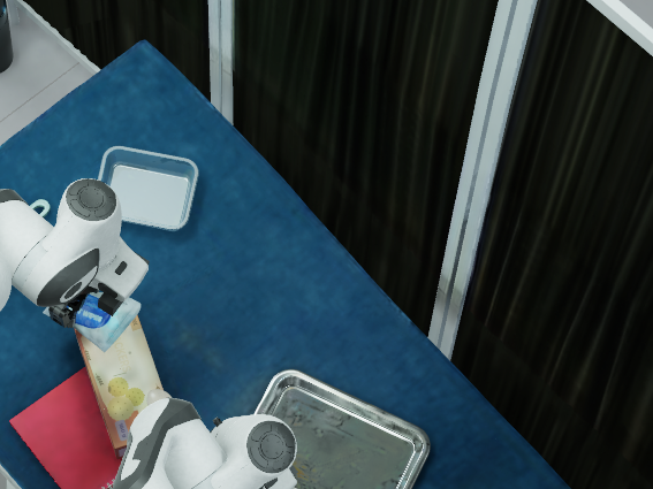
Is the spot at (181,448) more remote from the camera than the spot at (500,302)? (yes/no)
No.

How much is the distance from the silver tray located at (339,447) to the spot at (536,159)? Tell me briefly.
Best guess: 0.62 m.

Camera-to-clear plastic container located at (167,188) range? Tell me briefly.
Close to 4.43 m.

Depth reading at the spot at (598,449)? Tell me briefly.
Somewhere near 4.59 m.

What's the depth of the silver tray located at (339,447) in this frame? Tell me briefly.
4.30 m from the camera.

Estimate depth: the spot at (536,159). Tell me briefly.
Approximately 3.91 m.

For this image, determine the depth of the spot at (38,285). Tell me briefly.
Depth: 3.93 m.

